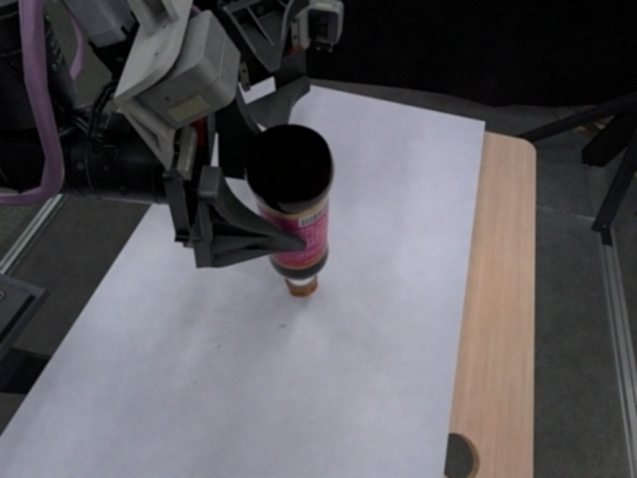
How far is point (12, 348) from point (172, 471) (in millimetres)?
338

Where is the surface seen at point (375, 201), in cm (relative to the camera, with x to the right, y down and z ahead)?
(9.1, -5.9, 54.1)

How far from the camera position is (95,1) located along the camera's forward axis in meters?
0.433

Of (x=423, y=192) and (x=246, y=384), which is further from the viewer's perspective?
(x=423, y=192)

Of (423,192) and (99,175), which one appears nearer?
(99,175)

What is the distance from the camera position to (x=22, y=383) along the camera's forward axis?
493 mm

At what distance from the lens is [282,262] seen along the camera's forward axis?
1.069 ft

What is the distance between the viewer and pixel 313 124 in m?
0.622

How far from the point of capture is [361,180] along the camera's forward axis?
1.842 feet

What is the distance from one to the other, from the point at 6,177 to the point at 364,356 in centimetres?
38.4

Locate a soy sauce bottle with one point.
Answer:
(297,162)

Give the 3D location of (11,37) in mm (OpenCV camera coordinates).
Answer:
(-134, -88, 147)

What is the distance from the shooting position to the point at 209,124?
8.29 inches

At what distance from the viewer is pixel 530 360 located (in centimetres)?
44.8

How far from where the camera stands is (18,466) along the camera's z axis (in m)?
0.376

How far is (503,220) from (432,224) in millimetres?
129

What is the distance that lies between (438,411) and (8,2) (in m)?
0.484

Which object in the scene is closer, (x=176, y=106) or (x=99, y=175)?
(x=176, y=106)
